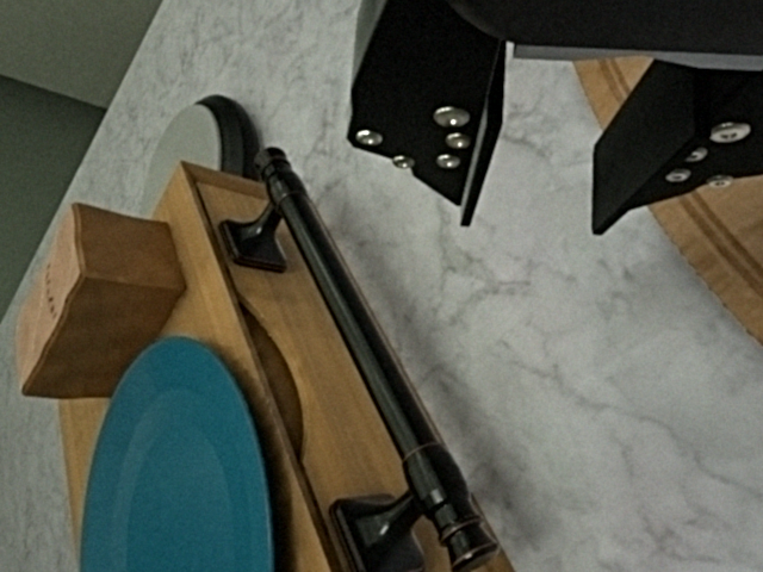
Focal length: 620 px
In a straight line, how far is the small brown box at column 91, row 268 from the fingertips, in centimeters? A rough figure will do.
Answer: Distance is 33 cm.
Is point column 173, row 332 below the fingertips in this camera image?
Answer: Yes.
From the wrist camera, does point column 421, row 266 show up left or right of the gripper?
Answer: Left for point column 421, row 266.
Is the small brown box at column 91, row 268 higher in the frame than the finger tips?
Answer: No.
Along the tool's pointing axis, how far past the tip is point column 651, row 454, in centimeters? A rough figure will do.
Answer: Something like 18 cm.
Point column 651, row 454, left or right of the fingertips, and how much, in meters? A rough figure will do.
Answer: Just about 0.09 m right.
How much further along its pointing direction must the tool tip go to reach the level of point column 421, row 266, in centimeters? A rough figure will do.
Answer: 30 cm from the fingertips.
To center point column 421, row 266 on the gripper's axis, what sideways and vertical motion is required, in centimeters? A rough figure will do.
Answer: In the gripper's own frame, pointing the fingers straight at point column 421, row 266 calls for a shift of 2 cm left and 5 cm up.
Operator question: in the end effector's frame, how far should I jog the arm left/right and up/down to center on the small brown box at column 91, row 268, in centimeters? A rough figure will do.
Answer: The gripper should go 23 cm left and 3 cm up.
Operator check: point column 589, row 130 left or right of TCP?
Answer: Right, no doubt.
